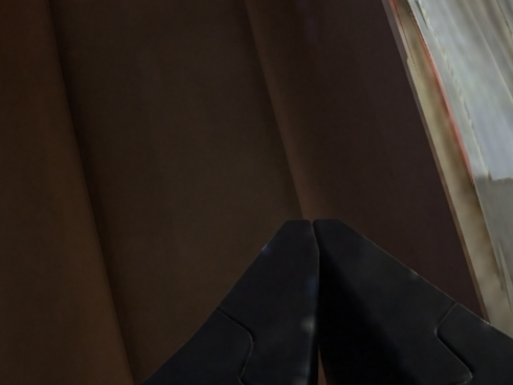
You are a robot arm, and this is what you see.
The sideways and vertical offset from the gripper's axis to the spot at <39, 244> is 7.6 centimetres left and 5.4 centimetres down.
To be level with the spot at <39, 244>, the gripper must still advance 9.7 centimetres.
